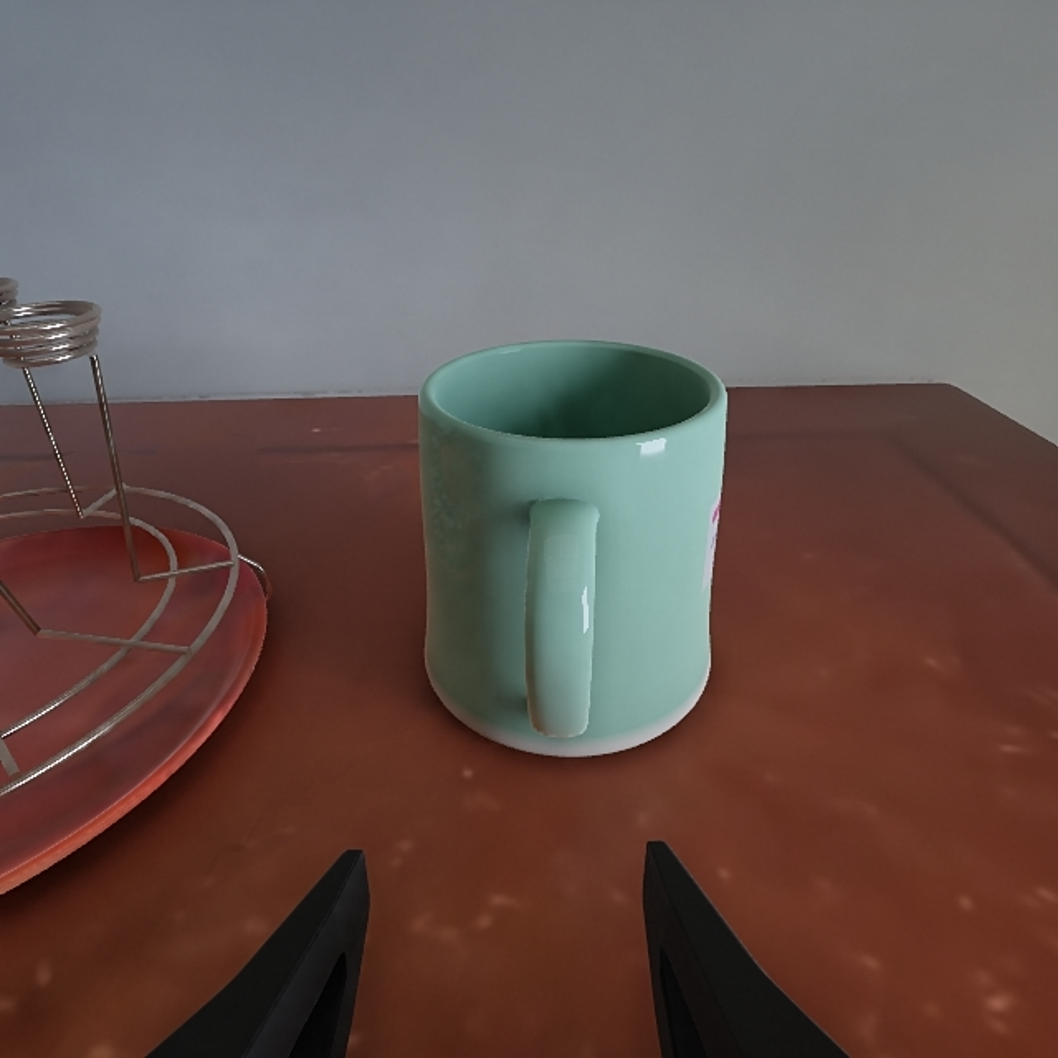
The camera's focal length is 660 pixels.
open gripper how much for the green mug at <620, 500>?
around 8.0 cm
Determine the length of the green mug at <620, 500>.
around 13.0 cm
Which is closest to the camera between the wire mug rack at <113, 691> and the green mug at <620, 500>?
the green mug
